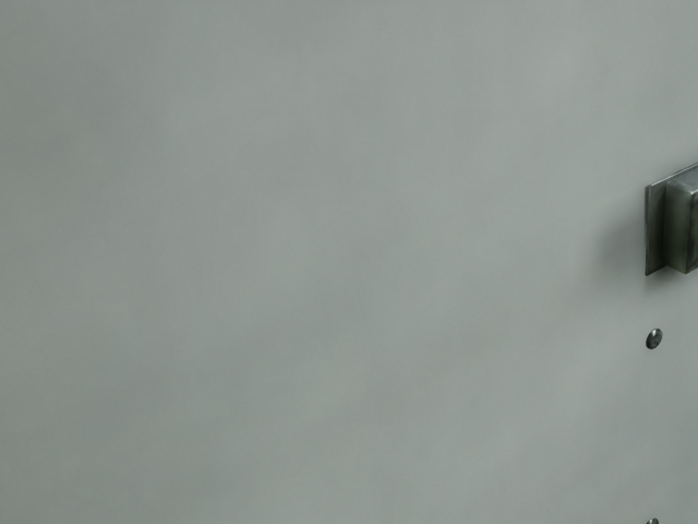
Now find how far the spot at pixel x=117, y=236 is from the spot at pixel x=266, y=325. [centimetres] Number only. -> 6.7
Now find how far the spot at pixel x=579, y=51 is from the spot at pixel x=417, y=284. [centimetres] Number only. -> 9.7
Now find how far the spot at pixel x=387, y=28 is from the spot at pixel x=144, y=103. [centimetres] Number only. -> 8.4
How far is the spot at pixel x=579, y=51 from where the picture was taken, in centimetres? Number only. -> 48.2
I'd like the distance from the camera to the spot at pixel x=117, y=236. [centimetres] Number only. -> 39.6
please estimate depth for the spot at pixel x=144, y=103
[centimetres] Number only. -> 38.5
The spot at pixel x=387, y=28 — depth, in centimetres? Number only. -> 42.7
